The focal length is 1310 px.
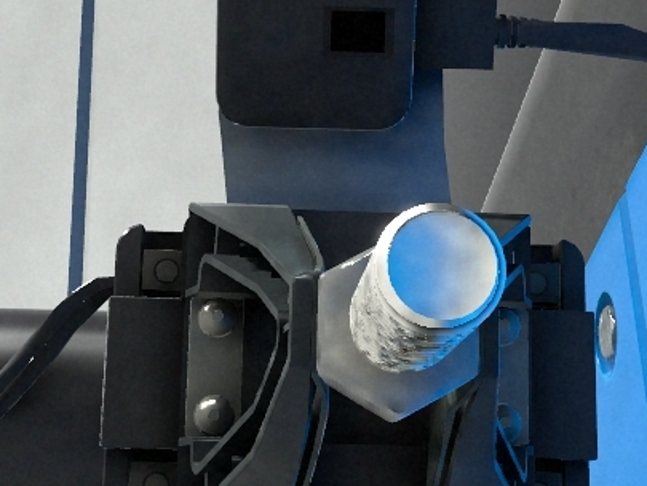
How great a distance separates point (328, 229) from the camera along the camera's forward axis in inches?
10.73

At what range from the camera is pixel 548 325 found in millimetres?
276

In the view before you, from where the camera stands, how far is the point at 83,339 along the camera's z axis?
0.348 metres

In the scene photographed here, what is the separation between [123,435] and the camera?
0.266 meters

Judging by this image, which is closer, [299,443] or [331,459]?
[299,443]

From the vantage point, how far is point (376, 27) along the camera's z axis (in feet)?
0.979

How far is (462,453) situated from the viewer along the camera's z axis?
0.214m

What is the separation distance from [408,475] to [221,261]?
2.32 inches

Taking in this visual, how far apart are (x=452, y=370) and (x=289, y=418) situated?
0.030m

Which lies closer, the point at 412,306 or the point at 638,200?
the point at 412,306

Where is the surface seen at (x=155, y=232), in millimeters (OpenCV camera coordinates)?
(-37, -2, 289)

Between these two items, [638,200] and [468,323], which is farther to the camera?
[638,200]

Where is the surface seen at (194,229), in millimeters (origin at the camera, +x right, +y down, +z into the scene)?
(-26, -3, 266)

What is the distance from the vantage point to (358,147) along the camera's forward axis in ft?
1.003

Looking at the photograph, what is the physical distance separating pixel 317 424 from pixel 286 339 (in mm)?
17

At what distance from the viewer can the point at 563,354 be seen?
275 millimetres

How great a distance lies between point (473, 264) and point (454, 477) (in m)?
0.080

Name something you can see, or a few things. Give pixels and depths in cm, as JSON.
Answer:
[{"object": "silver bolt", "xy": [419, 285], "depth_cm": 15.1}]
